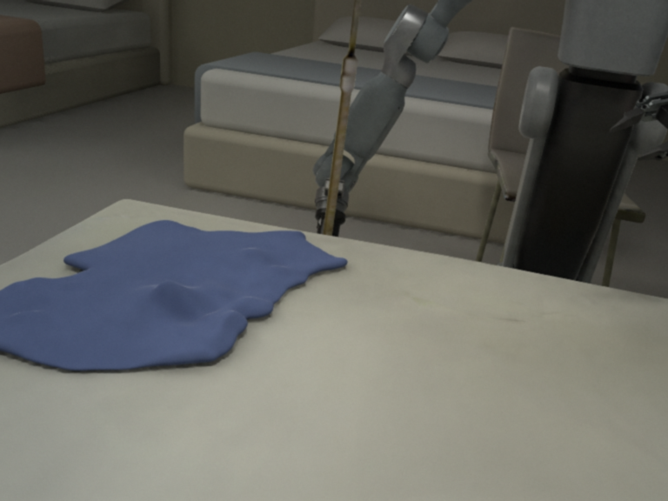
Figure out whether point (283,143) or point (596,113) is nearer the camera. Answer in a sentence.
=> That's point (596,113).
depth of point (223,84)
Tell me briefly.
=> Around 9.1 feet.
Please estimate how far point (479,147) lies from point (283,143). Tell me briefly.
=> 2.7 feet
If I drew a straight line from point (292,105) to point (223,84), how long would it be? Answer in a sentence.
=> That's roughly 1.0 feet.
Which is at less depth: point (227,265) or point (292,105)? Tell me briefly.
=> point (227,265)
